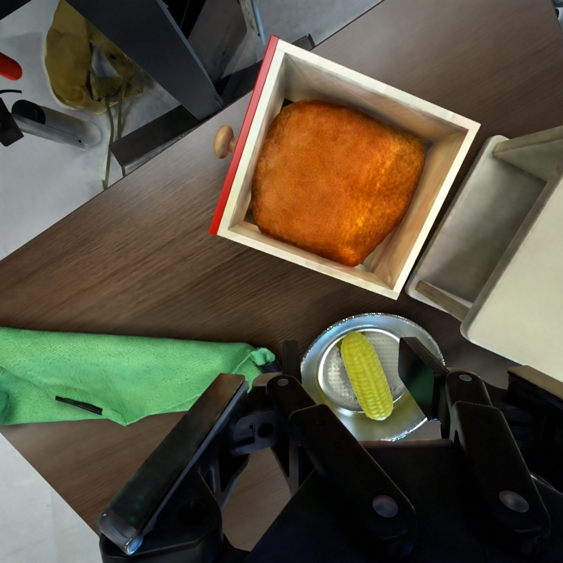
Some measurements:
(1) The yellow corn cob @ (368, 385) is how far from the point at (214, 204)? (in centimeters) Just the number.
Solution: 21.1
(2) The point at (517, 323) is how far from the point at (313, 561)? (in centimeters) Just the number.
Solution: 19.1
(3) The point at (379, 20) is how far from the point at (511, 375)? (in centimeters) Just the number.
Solution: 27.1
(4) The point at (29, 472) is how far from the point at (214, 123)? (in centimeters) Just the number.
Solution: 155.9
(5) Need depth of the yellow corn cob @ (368, 385) from the camera. (in centimeters) Just the number.
Solution: 29.2
